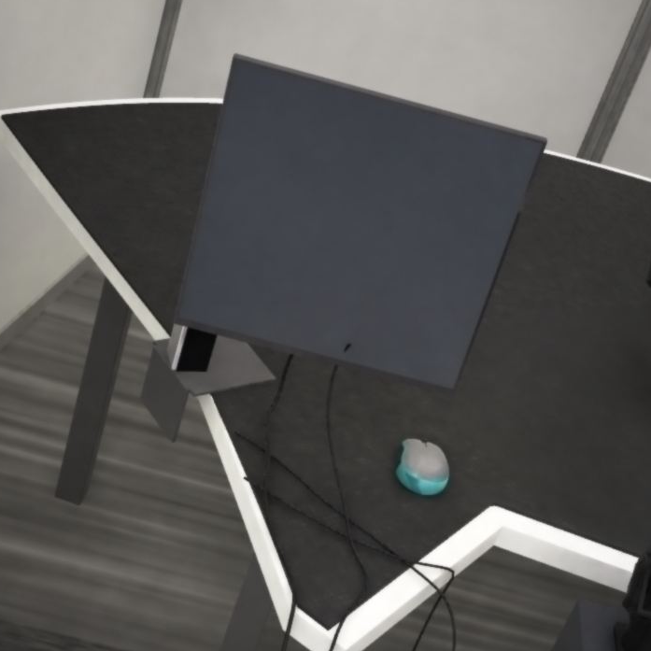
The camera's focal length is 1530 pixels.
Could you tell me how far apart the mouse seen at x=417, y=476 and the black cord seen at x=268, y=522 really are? about 0.22 m
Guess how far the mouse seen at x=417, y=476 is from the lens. about 1.87 m
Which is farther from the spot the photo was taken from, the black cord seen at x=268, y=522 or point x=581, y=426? point x=581, y=426
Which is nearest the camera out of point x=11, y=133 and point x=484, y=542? point x=484, y=542
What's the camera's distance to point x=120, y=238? about 2.16 m
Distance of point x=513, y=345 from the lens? about 2.21 m
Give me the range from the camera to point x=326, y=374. about 2.03 m
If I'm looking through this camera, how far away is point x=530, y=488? about 1.95 m
